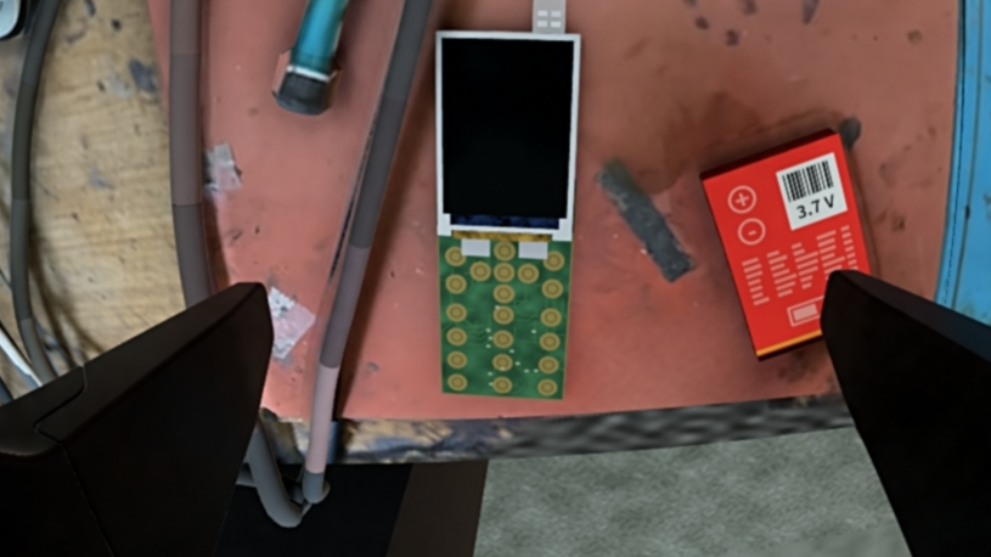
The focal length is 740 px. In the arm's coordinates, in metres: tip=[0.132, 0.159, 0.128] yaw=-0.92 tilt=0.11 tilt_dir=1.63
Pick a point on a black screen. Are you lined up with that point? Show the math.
Black screen: pixel (523, 162)
Spot straight below the gripper: (559, 183)
Error right in the picture ≈ -0.009 m
Error up in the picture ≈ 0.005 m
Picture right, in the arm's axes = (cos(yaw), sin(yaw)) = (cos(-0.92), sin(-0.92)) = (0.606, -0.796)
Picture up, in the arm's axes = (-sin(yaw), cos(yaw)) = (0.796, 0.606)
Move = error right × picture right + error up × picture up = -0.009 × (0.606, -0.796) + 0.005 × (0.796, 0.606) = (-0.001, 0.010) m
Target = tip + move = (0.132, 0.159) + (-0.001, 0.010) = (0.131, 0.169) m
Length of the move = √((-0.001)² + 0.010²) = 0.010 m
Lined up (within 0.02 m)? 0.010 < 0.02, so yes
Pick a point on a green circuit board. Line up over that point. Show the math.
Green circuit board: pixel (514, 319)
Spot straight below the gripper: (559, 183)
Error right in the picture ≈ -0.011 m
Error up in the picture ≈ -0.037 m
Picture right, in the arm's axes = (cos(yaw), sin(yaw)) = (cos(-0.92), sin(-0.92)) = (0.606, -0.796)
Picture up, in the arm's axes = (-sin(yaw), cos(yaw)) = (0.796, 0.606)
Move = error right × picture right + error up × picture up = -0.011 × (0.606, -0.796) + (-0.037) × (0.796, 0.606) = (-0.036, -0.014) m
Target = tip + move = (0.132, 0.159) + (-0.036, -0.014) = (0.096, 0.145) m
Length of the move = √((-0.036)² + (-0.014)²) = 0.039 m
Lined up already (within 0.02 m)? 0.039 ≥ 0.02, so no
